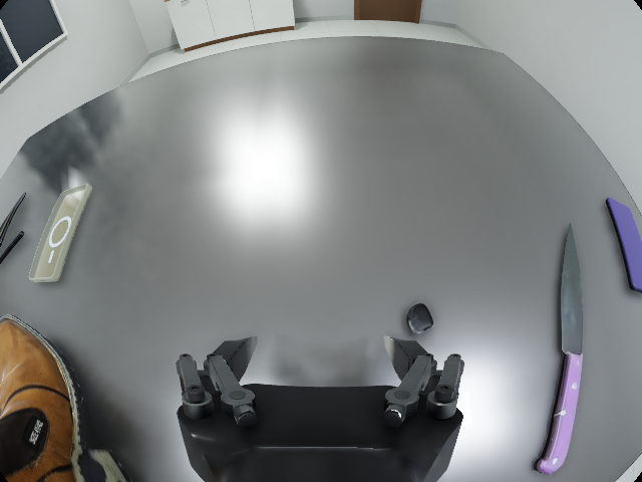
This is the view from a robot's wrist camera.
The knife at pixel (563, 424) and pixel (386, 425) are 0.224 meters apart.
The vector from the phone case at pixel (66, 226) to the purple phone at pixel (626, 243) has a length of 0.803 meters.
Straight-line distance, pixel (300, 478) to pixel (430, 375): 0.091 meters.
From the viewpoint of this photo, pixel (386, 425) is 0.067 meters away.
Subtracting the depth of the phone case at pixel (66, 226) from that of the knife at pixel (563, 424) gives -0.146 meters.
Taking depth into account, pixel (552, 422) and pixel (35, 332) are 0.526 meters apart.
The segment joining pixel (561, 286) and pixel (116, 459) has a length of 0.456 meters.
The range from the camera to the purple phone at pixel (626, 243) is 0.207 meters.
